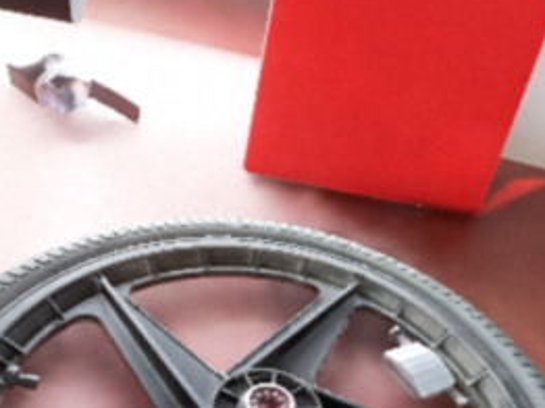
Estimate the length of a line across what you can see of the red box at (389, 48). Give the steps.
Actual size ≈ 30.3 cm
Endpoints: (268, 19), (528, 83)
Apparent size = √((528 - 268)² + (83 - 19)²) = 268 px
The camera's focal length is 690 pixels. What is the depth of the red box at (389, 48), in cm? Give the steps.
Depth = focal length × actual size / apparent size = 690 × 30.3 / 268 = 78.0 cm
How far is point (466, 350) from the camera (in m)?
0.584
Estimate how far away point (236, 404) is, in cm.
47.7
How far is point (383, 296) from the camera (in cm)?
63.0
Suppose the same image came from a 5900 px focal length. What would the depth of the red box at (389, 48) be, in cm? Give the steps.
Depth = focal length × actual size / apparent size = 5900 × 30.3 / 268 = 667.1 cm
